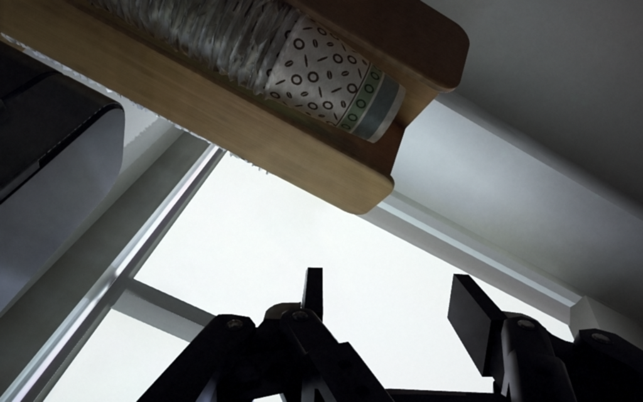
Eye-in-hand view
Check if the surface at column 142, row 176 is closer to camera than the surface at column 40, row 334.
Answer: No
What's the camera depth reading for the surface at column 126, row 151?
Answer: 1.011 m
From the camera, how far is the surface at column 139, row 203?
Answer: 1.149 m
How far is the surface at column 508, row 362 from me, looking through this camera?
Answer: 0.099 m
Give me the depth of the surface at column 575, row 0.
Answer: 1.612 m
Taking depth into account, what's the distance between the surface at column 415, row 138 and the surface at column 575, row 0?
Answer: 0.827 m
